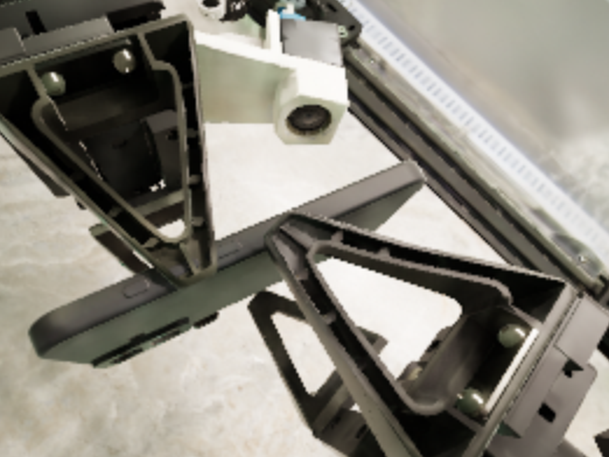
| depth of point column 484, row 3 | 24.5 inches |
| the black phone case at column 243, row 259 distance from viewpoint | 4.7 inches |
| point column 418, row 17 distance from viewpoint | 22.9 inches |
